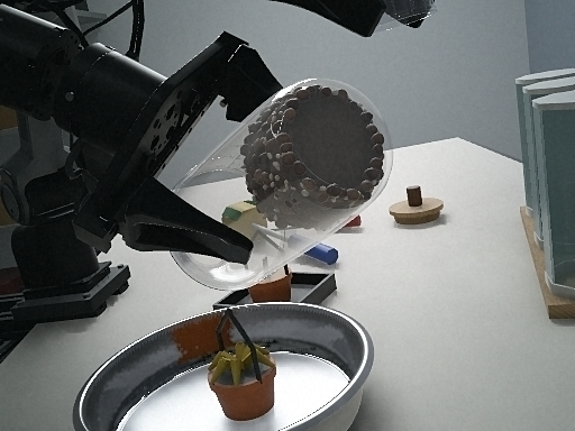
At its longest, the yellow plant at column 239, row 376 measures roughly 0.076 metres.
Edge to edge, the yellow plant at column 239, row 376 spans 0.054 metres.
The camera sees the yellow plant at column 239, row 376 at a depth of 0.466 metres.
